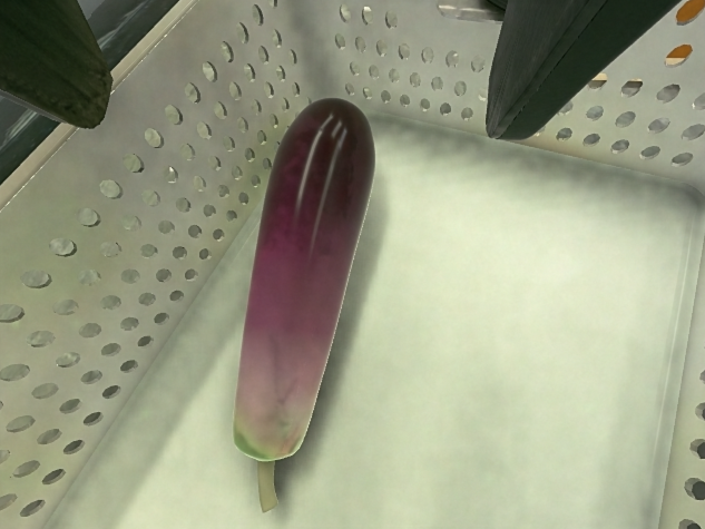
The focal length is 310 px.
The purple eggplant @ x=300, y=332 appears at a camera distance of 11 centimeters.
The spot at pixel x=674, y=217 appears at a camera distance of 13 centimeters.
The spot at pixel x=340, y=324 appears at a camera distance of 13 centimeters.
The spot at pixel x=352, y=488 appears at a camera distance of 11 centimeters.
The spot at pixel x=162, y=474 appears at a camera distance of 12 centimeters.
The spot at pixel x=350, y=67 appears at a camera distance of 16 centimeters.
Out of the spot at pixel x=246, y=265 and the spot at pixel x=508, y=491, the one further from the camera is the spot at pixel x=246, y=265.
